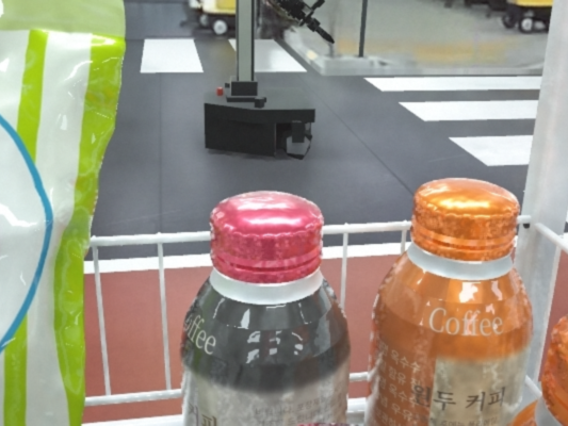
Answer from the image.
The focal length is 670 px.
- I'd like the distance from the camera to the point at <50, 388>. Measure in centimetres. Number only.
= 22.2
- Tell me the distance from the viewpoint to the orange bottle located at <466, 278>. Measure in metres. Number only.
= 0.234
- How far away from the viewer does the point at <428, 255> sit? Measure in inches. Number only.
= 9.4
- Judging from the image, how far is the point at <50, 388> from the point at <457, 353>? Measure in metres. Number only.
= 0.138
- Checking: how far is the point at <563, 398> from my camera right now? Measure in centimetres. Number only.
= 15.0
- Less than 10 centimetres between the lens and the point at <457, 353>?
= No.
